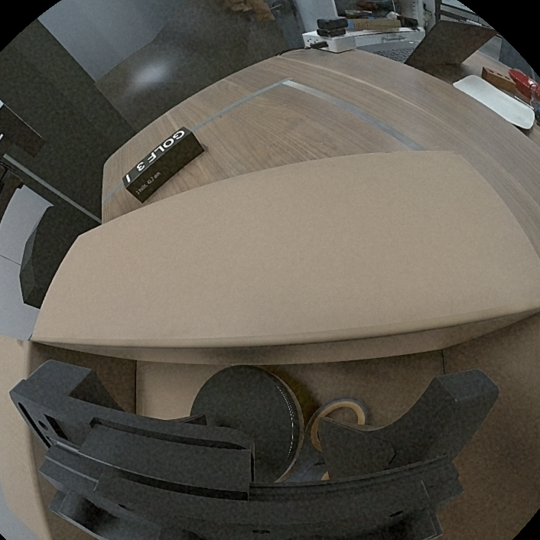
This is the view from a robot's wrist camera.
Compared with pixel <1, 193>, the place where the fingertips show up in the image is lower.
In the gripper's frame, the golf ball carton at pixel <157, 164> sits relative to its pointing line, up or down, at 0.204 m up.
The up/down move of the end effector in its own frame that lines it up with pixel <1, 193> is 0.178 m up.
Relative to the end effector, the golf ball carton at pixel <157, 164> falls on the left.
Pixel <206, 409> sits 0.043 m from the gripper's fingertips.
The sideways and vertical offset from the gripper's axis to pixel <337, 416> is 0.058 m right and 0.017 m down.
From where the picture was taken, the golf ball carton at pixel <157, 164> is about 0.316 m away.
